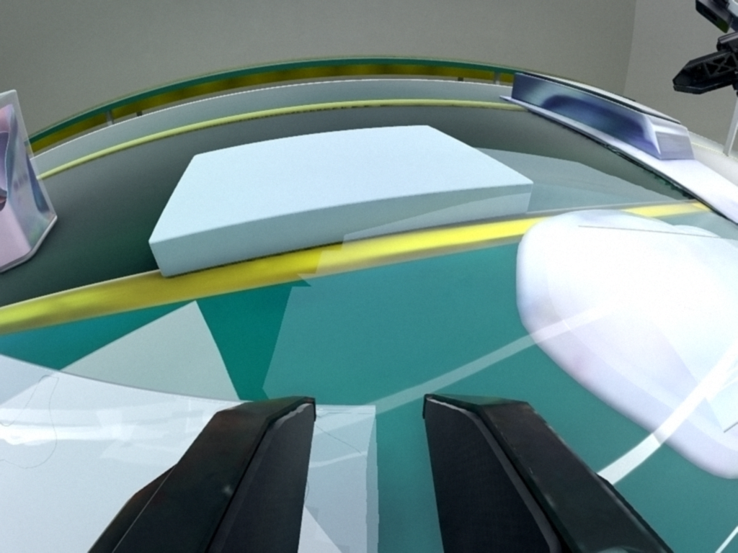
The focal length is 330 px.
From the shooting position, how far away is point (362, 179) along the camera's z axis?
0.537 feet

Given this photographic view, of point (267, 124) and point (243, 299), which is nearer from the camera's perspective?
point (243, 299)

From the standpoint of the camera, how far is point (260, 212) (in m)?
0.137

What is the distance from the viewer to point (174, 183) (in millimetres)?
234

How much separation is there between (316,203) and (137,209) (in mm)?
163

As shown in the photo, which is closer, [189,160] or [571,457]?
[571,457]

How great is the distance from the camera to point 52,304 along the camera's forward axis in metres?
0.118

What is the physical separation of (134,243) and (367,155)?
15.5 centimetres

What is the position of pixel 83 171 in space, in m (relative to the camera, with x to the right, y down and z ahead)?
(-0.376, -0.139, 0.310)

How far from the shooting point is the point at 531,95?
49.9 centimetres

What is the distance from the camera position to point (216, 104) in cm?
53.4

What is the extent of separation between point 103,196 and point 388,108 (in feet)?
1.223

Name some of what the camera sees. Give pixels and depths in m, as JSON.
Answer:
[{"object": "white board", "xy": [719, 192], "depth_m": 0.267}, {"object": "container", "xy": [1, 269], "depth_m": 0.143}, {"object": "white box", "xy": [287, 202], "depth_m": 0.144}]

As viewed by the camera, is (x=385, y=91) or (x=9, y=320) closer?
(x=9, y=320)

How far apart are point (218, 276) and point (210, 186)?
2.52 inches

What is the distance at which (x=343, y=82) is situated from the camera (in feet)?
2.197

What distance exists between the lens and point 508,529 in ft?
0.073

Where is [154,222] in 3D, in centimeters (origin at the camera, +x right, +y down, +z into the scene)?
(-14.1, -3.6, 18.6)
